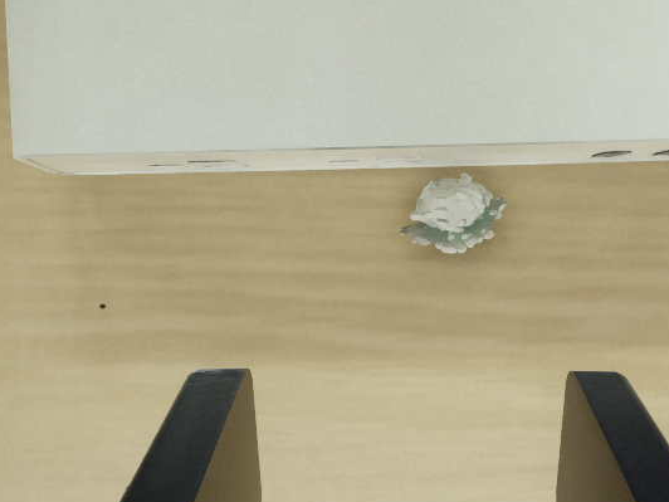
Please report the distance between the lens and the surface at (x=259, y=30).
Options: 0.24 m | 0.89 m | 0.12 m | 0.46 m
0.12 m
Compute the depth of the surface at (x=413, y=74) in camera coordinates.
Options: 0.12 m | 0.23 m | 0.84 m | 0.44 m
0.12 m
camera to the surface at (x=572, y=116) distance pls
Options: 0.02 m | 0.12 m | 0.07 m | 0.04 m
0.12 m
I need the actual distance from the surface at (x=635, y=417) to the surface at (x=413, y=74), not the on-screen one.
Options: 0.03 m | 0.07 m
0.07 m
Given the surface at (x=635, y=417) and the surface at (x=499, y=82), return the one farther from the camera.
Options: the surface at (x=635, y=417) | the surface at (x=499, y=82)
the surface at (x=499, y=82)
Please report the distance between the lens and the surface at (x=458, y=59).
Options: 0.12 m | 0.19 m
0.12 m
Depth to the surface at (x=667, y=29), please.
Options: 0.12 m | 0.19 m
0.12 m
